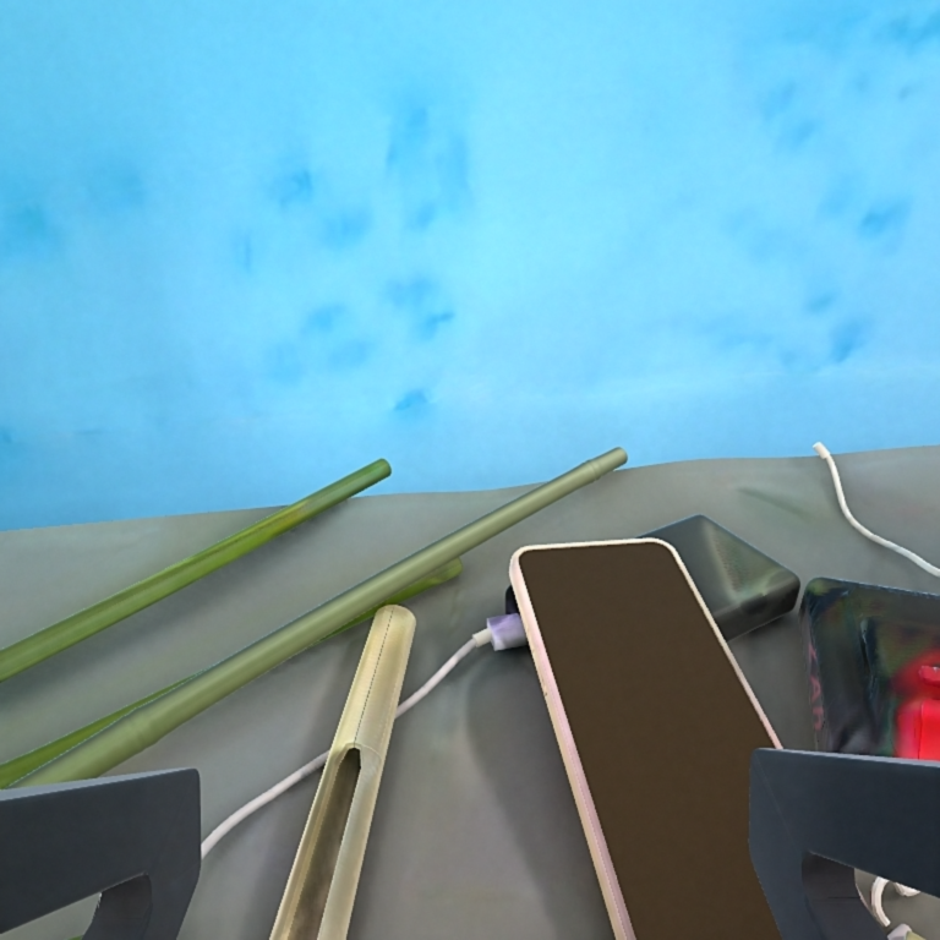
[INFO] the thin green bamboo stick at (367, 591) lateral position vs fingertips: Left 4.7 centimetres
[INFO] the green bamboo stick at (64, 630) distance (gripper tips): 29.5 centimetres
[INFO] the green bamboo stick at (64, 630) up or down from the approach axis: Down
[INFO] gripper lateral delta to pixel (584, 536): Right 6.5 centimetres
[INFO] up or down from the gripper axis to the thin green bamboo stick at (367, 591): Down
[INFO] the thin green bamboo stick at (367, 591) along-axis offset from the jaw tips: 23.4 centimetres
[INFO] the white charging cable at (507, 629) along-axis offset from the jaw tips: 23.3 centimetres
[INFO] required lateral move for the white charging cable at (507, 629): Right
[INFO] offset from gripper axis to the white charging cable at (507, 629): Right 1.7 centimetres and down 3.8 centimetres
